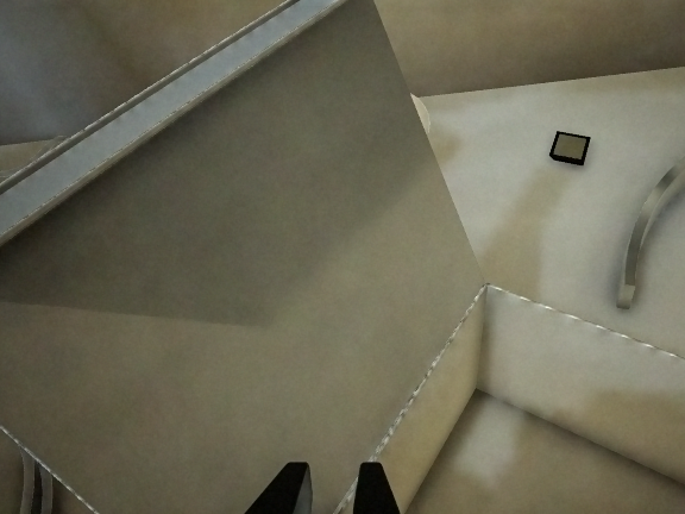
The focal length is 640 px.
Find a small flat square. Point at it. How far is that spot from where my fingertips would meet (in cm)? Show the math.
Where the fingertips would meet: pixel (336, 481), depth ≈ 12.7 cm
Small flat square: pixel (571, 142), depth ≈ 44.5 cm
Ahead = object depth − fingertip depth = 44.5 − 12.7 = 31.8 cm
Right of the fingertips ≈ 11.9 cm
Down from the fingertips ≈ -12.5 cm
Distance = √(ahead² + right² + down²) = √(31.8² + 11.9² + (-12.5)²) = 36.2 cm
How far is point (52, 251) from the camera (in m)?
0.125
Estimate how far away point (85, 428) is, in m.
0.134
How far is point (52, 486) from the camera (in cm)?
28.1
